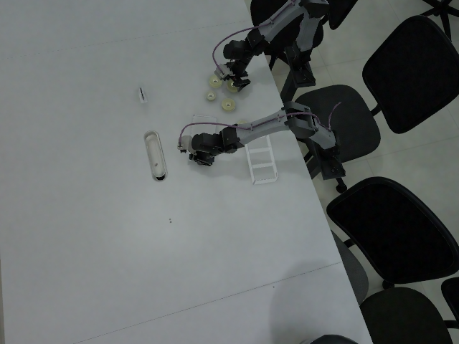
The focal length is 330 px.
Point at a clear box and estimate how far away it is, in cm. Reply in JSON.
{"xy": [259, 164], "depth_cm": 132.9}
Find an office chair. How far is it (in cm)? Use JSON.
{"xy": [391, 245], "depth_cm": 138.6}
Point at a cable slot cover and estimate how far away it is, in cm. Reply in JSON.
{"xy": [153, 143], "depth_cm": 139.5}
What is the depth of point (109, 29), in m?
1.551
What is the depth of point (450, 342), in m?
1.514
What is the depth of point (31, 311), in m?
1.130
